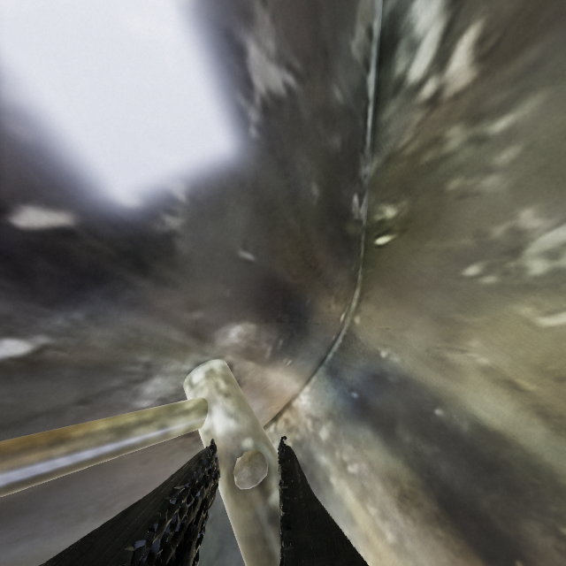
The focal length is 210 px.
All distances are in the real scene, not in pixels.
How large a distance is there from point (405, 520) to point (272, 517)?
204 mm

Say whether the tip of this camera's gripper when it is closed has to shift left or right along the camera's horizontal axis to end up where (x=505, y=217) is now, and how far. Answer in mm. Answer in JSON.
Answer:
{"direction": "right", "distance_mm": 133}

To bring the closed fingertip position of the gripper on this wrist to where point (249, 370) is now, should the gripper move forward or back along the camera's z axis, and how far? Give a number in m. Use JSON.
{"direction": "forward", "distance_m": 0.099}

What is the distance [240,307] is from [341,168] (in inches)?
4.60

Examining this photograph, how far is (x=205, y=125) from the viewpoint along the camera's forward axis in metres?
0.084

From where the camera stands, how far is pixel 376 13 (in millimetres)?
101

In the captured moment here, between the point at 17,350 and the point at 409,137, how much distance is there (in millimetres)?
219

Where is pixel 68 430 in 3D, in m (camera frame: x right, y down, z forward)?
(-0.088, 0.060, 0.084)

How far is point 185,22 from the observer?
0.067m

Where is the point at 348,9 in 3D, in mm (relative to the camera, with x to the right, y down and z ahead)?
(29, -123, 93)

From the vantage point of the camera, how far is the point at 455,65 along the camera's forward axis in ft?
0.307

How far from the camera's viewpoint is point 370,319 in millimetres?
241

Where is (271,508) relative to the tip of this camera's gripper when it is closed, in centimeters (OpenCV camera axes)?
(0.9, 2.4, 0.1)

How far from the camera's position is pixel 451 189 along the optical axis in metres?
0.122

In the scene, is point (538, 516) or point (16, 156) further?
point (538, 516)

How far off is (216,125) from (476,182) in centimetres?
13.5

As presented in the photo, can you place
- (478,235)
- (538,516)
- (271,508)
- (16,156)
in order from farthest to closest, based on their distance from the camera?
(538,516) → (478,235) → (271,508) → (16,156)

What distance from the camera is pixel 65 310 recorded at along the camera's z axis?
0.086 meters

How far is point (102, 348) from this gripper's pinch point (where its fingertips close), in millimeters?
88

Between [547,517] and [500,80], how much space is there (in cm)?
28.4

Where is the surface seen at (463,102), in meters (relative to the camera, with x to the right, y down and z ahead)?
(0.086, -0.086, 0.098)

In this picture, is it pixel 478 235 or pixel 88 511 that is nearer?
pixel 478 235

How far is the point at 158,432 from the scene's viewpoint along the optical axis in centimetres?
10.3

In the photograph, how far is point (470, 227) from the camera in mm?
125

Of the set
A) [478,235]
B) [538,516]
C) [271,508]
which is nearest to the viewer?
[271,508]

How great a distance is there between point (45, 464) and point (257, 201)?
5.45 inches
